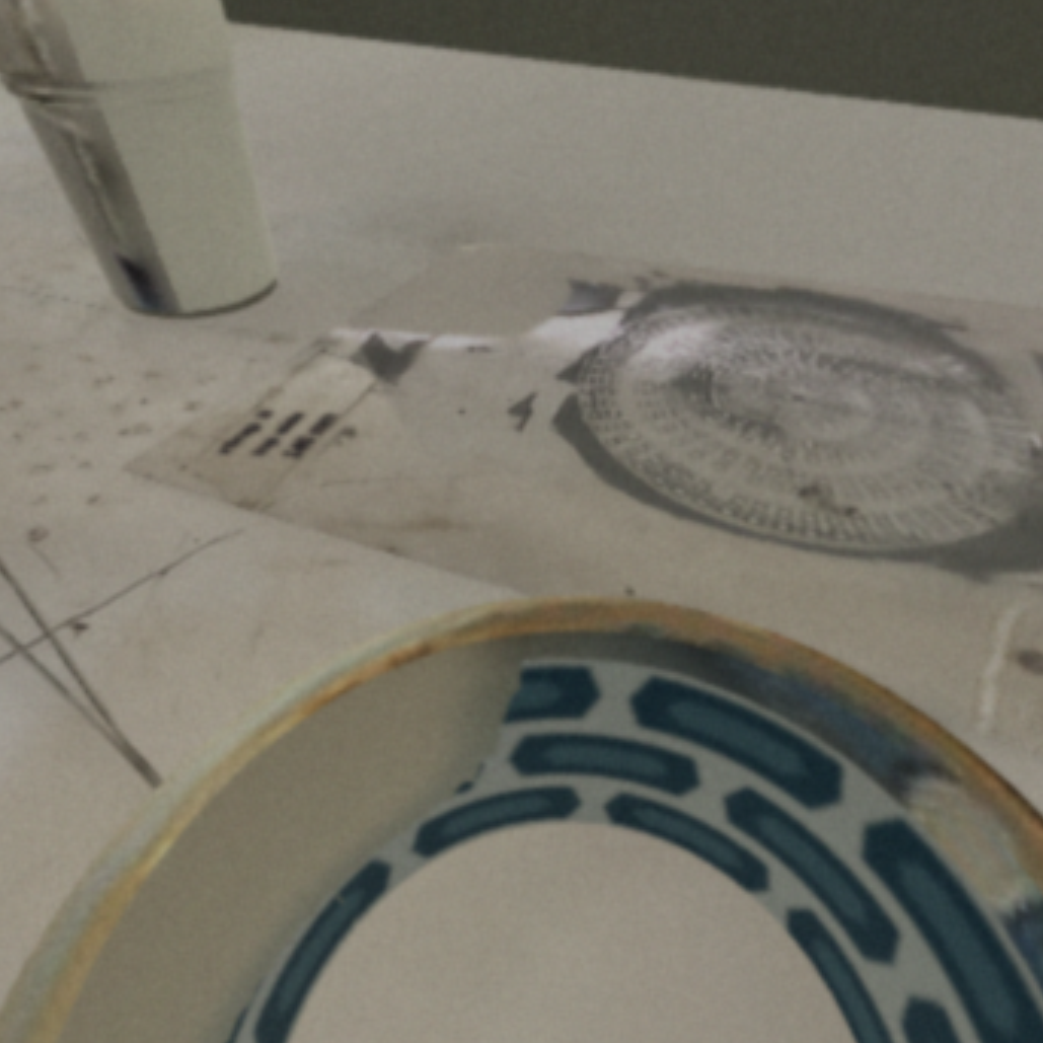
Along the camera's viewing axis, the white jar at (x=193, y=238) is 217 mm out.
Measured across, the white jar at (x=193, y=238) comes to 58 mm.
